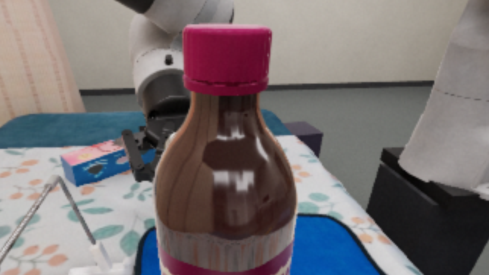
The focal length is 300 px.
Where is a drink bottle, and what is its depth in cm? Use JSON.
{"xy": [214, 230], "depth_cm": 10.2}
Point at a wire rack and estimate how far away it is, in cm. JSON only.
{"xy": [104, 260], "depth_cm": 32.0}
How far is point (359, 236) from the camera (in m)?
0.397
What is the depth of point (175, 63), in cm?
38.2
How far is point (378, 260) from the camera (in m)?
0.359
